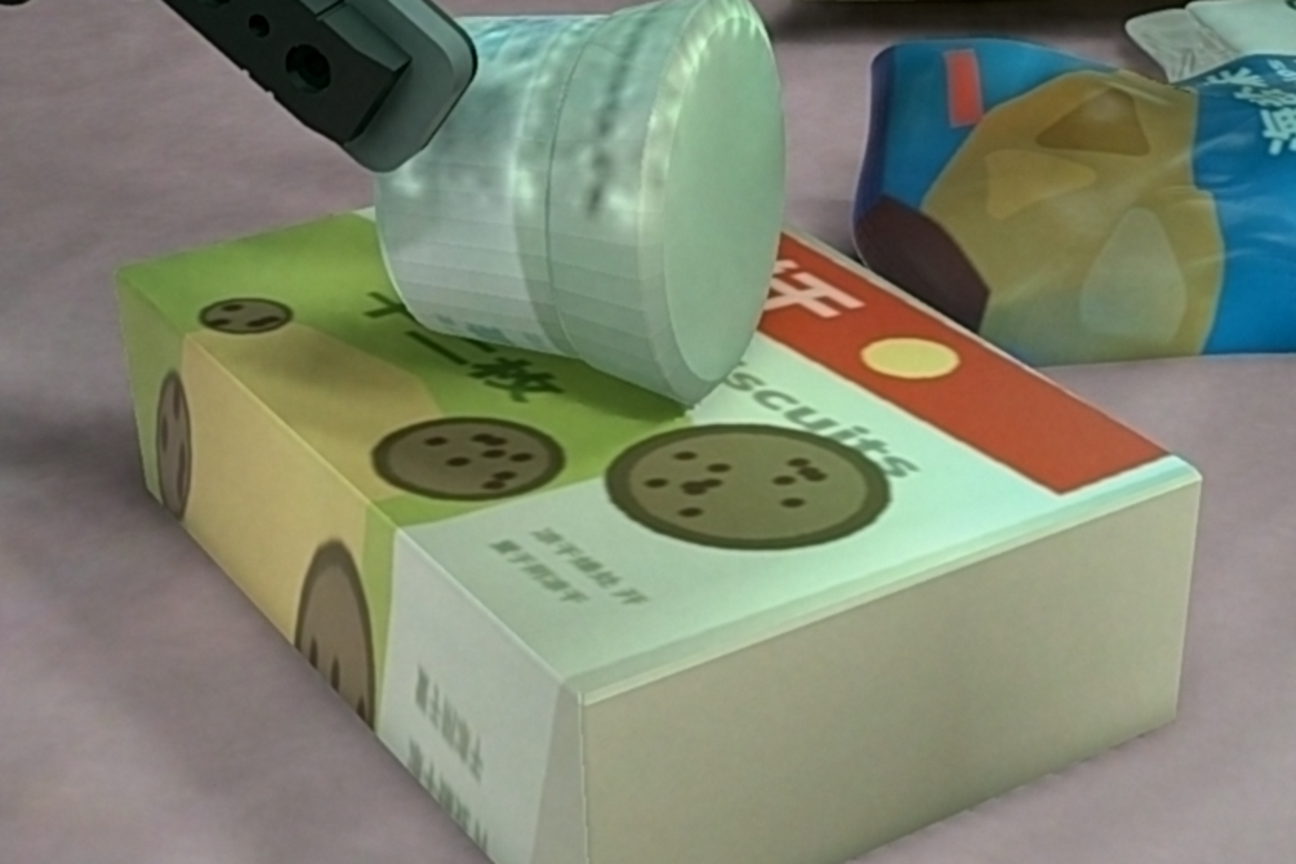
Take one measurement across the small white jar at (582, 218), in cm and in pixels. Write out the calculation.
True size ≈ 5.0 cm
Endpoints: (570, 15), (591, 365)
Size in pixels = √((591 − 570)² + (365 − 15)²) = 351 px
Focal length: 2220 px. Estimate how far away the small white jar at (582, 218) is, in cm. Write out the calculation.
Distance = focal length × true size / size in pixels = 2220 × 5.0 / 351 = 31.6 cm
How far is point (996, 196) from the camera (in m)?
0.437
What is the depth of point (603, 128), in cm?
30.0
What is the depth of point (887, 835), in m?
0.303
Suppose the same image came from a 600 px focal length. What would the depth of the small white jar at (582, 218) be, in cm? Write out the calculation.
Distance = focal length × true size / size in pixels = 600 × 5.0 / 351 = 8.5 cm
